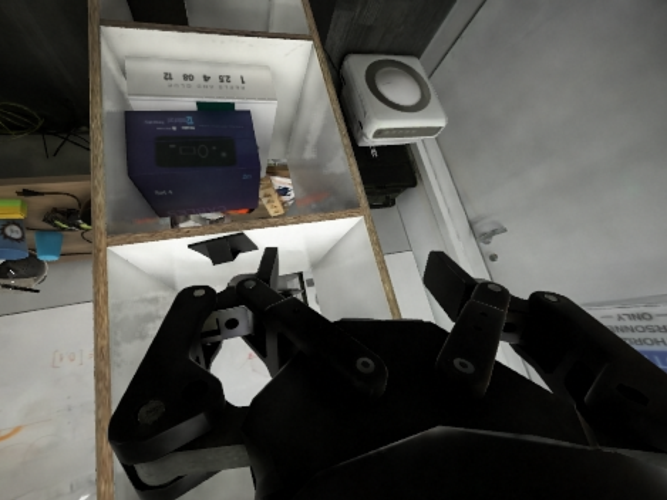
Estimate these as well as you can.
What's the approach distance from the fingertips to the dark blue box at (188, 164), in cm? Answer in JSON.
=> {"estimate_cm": 25.2}
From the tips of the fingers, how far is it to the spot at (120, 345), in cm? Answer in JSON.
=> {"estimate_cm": 25.0}
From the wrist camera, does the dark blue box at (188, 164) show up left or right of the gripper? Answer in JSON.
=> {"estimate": "left"}
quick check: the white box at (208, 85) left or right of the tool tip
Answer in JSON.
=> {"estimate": "left"}
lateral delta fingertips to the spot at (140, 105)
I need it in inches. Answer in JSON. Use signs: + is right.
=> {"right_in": -10.2}
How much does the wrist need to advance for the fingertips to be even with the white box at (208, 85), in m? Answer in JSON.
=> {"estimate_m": 0.325}
